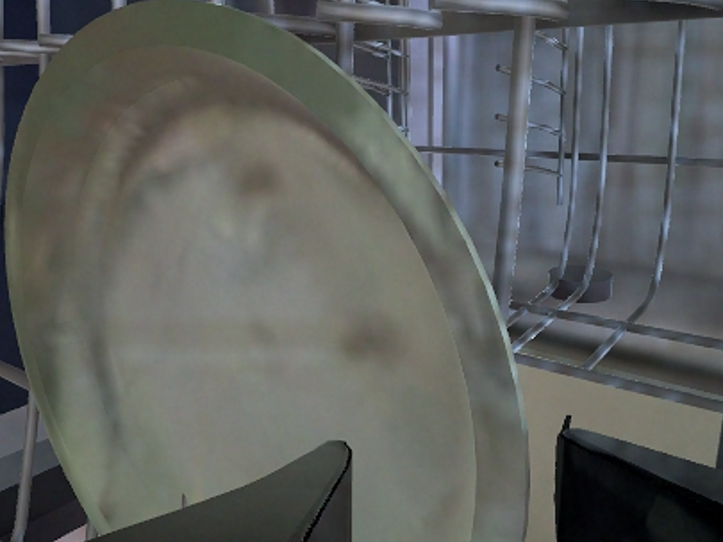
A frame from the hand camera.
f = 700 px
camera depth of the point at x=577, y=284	39 cm
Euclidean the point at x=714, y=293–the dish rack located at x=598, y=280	7 cm
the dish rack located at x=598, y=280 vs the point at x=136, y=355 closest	The point at x=136, y=355
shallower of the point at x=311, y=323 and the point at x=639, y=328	The point at x=311, y=323
